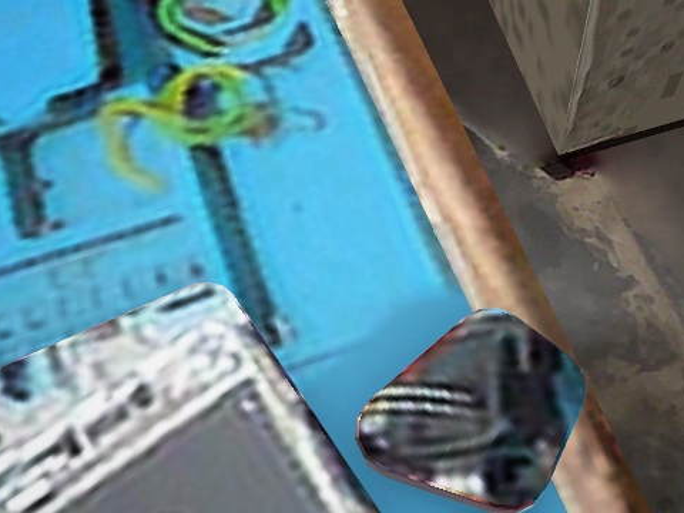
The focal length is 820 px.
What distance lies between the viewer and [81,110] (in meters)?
0.21

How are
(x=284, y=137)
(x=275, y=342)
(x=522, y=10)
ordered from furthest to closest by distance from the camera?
(x=522, y=10), (x=284, y=137), (x=275, y=342)

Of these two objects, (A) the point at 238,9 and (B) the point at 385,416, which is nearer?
(B) the point at 385,416

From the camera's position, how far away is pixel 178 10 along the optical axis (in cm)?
21.9

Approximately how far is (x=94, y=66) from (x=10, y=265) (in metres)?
0.06

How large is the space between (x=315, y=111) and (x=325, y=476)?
0.300 feet

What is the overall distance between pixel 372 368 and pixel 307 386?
14 millimetres

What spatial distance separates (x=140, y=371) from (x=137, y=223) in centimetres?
4.3

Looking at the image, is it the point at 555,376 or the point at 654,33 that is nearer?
the point at 555,376

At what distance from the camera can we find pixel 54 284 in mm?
188

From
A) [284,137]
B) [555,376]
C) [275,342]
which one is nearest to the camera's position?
[555,376]

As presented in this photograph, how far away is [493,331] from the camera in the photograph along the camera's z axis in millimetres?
161

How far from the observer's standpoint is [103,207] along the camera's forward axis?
195 millimetres

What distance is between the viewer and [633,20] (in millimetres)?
769

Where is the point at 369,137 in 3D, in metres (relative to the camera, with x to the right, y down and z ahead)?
(0.007, -0.028, 0.195)

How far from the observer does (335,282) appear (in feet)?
0.59

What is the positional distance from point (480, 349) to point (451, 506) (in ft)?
0.10

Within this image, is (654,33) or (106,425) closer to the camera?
(106,425)

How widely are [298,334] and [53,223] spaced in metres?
0.07

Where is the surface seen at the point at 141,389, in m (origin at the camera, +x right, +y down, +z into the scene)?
(-0.039, 0.026, 0.161)

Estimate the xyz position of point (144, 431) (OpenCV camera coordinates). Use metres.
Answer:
(-0.038, 0.033, 0.157)

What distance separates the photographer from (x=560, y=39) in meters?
0.84

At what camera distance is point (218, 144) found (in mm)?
199
